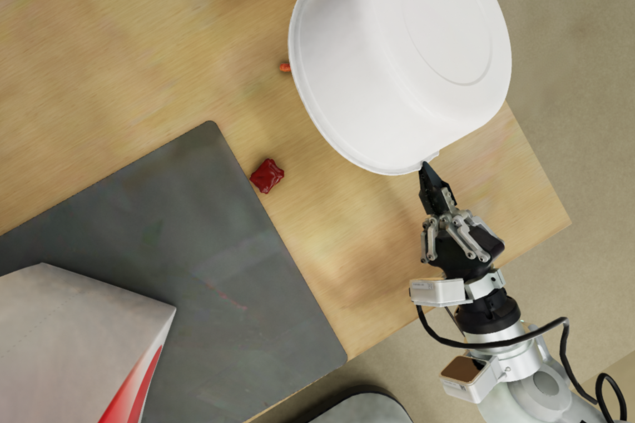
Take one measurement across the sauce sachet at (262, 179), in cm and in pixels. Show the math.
Real span ~ 4.0 cm
Edge pixels: (255, 187), (276, 166)
Span in pixels = sqrt((276 - 255)**2 + (187 - 166)**2) = 30 px
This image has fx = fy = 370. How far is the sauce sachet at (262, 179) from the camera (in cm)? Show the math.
Depth = focal length * real span / span in pixels = 370 * 4.0 / 30 = 49.3 cm
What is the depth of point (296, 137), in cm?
52.4
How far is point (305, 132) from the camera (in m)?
0.524
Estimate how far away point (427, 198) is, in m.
0.421
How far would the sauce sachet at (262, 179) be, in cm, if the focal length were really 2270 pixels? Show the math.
Depth = focal length * real span / span in pixels = 2270 * 4.0 / 30 = 302.7 cm
